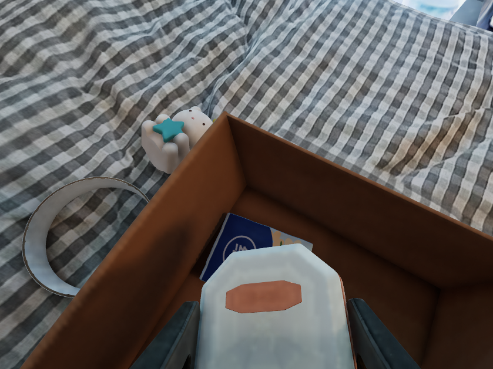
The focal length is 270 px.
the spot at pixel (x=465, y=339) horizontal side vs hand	right
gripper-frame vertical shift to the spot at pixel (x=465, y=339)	0.08 metres down
